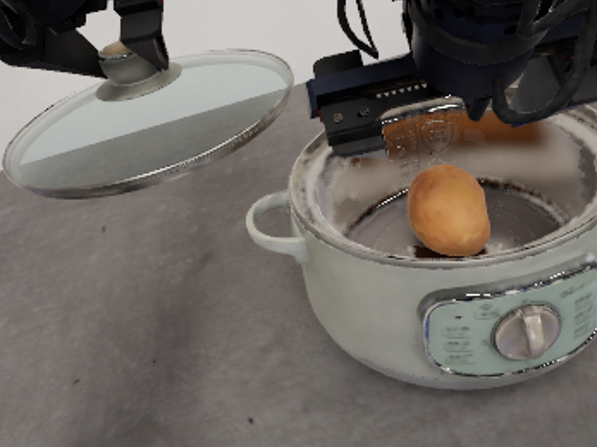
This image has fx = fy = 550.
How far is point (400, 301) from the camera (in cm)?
34.1
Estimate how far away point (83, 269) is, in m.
0.627
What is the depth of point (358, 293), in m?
0.358
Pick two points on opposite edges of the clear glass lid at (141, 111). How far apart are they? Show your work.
Real size ≈ 23.1 cm
Edge pixels: (3, 157), (287, 63)
Apparent size = √((287 − 3)² + (157 − 63)²) = 299 px
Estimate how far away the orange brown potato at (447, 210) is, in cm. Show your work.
Real size ≈ 6.0 cm
Edge pixels: (407, 210), (486, 210)
Apparent size = 486 − 407 = 79 px
Distance from the camera = focal length × real size ÷ apparent size = 550 × 6.0 ÷ 79 = 41.8 cm
